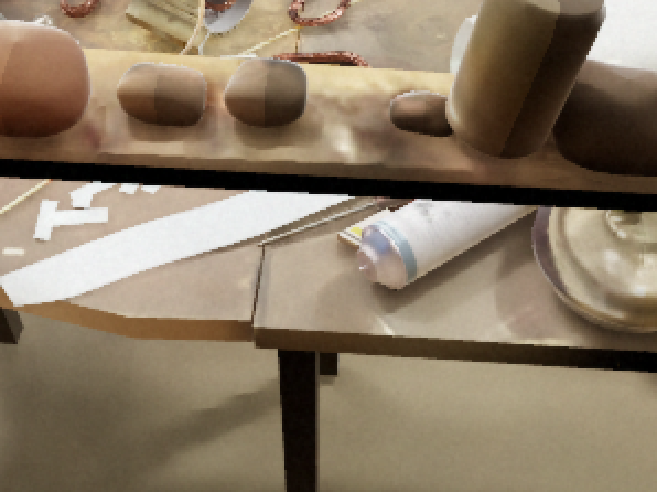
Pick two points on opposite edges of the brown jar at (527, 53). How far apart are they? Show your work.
Physical size ≈ 8.0 cm
Edges: (472, 27), (577, 77)
Apparent size = √((577 − 472)² + (77 − 27)²) = 116 px
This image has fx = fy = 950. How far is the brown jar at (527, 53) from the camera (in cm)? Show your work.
Depth = focal length × physical size ÷ apparent size = 950 × 8.0 ÷ 116 = 65.5 cm
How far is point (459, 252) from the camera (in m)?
0.91
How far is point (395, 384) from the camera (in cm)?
177.1
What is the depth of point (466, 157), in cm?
70.7
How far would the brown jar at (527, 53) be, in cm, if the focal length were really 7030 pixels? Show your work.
Depth = focal length × physical size ÷ apparent size = 7030 × 8.0 ÷ 116 = 484.8 cm
